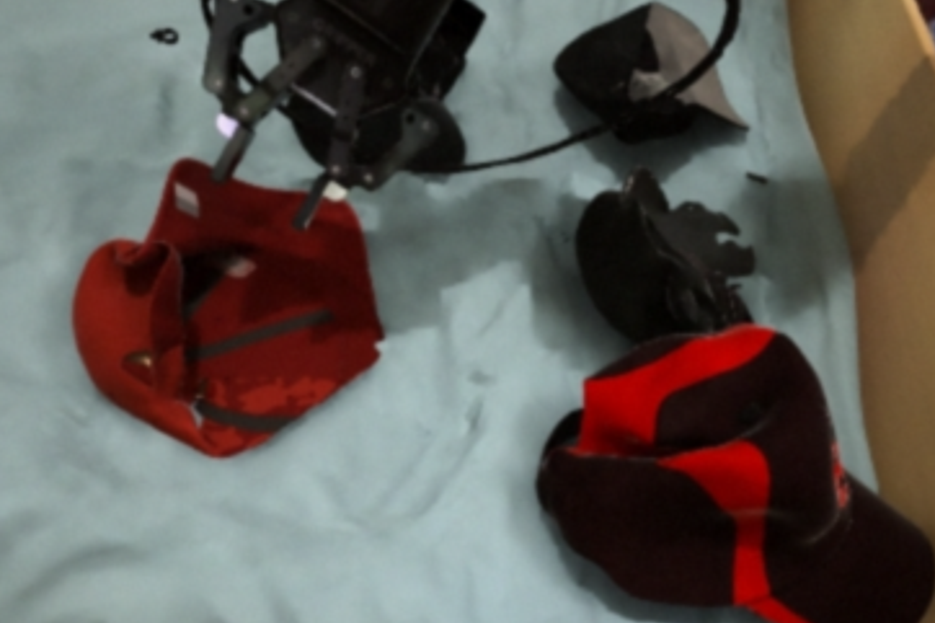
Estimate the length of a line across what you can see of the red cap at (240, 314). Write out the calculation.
Physical size ≈ 15.5 cm
Edges: (149, 231), (330, 396)
Size in the image = sqrt((330 - 149)^2 + (396 - 231)^2) = 245 px
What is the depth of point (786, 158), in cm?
80.6
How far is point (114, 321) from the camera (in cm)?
42.1
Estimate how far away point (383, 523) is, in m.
0.43
